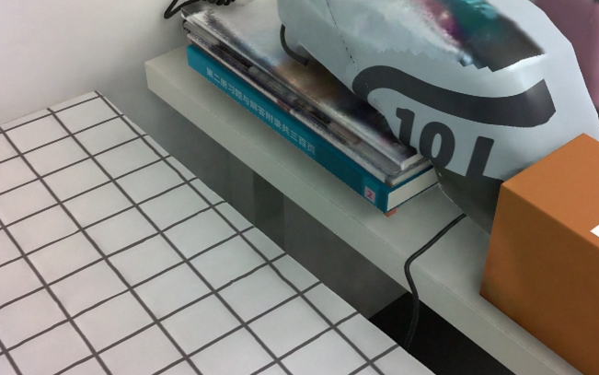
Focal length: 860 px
(1) How far from the camera would you say the brown cardboard box located at (569, 286) is? In mm, please. Just the number.
Solution: 543
(2) From the thin book located at (394, 180), how far is the teal book located at (334, 158)? In mm, please. Just the number.
Solution: 57
(3) How far is the surface at (42, 88) from where the picture was taken? In mm, please. Just the number.
Solution: 803
(4) Tell me the distance between the camera and the teal book located at (334, 158). In mm, please. Just the number.
Solution: 667
(5) I need to know which is nearer the camera, the surface at (270, 175) or the surface at (403, 34).
Solution: surface at (403, 34)
(6) Quick one: depth of the surface at (543, 132)? In mm, please. Just the number.
Solution: 601
